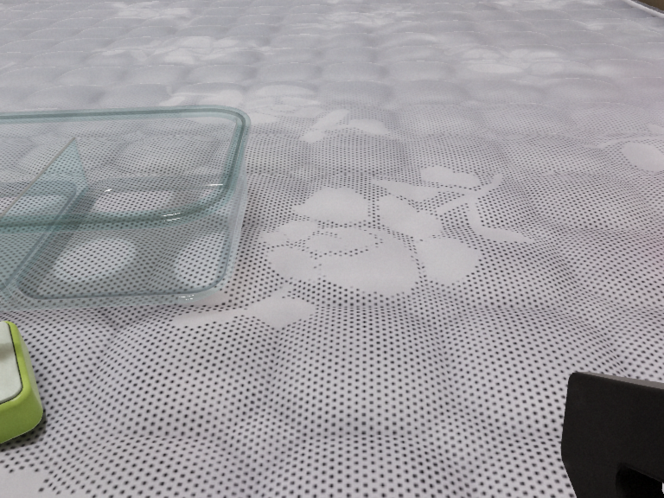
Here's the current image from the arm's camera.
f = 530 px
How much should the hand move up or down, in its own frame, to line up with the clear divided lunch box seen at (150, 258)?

Down 1.5 cm

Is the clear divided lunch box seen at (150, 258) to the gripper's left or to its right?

Left

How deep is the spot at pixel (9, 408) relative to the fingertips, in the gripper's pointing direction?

Roughly 9.3 cm

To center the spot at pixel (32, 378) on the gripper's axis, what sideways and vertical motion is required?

Left 9.9 cm; down 5.3 cm

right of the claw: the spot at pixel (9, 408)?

No

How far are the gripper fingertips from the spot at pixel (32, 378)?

Roughly 15.9 cm

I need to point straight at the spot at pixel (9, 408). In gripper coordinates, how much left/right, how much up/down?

Left 9.6 cm; down 5.3 cm

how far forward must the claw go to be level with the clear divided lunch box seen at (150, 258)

Roughly 14.9 cm

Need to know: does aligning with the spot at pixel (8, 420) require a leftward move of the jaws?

Yes

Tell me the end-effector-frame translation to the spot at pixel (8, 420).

Left 9.7 cm; down 5.8 cm; forward 9.3 cm

